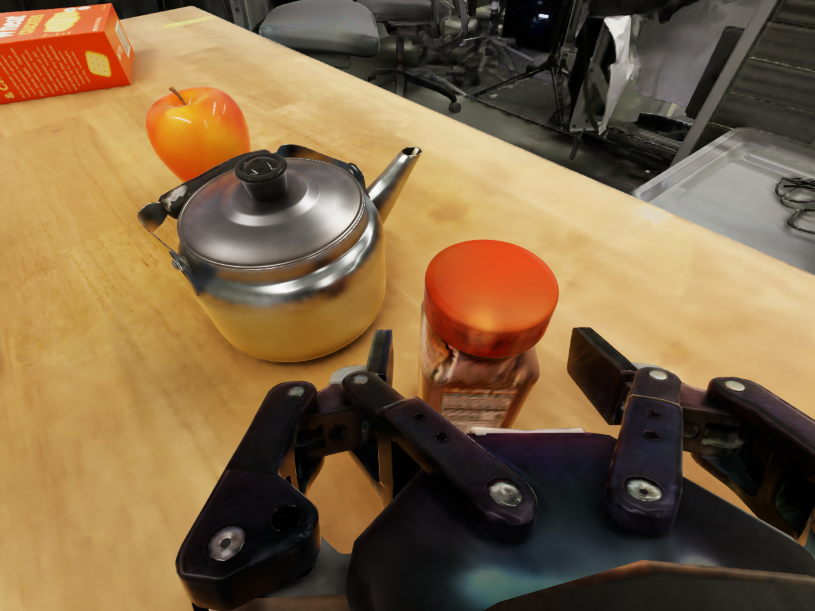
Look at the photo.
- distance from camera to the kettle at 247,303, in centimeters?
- Looks like 18.0 cm.
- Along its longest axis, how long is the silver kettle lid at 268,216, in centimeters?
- Roughly 9.5 cm at its longest.
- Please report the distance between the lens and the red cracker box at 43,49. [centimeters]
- 44.9 cm.
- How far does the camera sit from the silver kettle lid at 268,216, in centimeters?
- Looks like 18.4 cm.
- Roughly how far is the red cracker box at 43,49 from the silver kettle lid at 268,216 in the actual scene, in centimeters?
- My estimate is 51.6 cm.
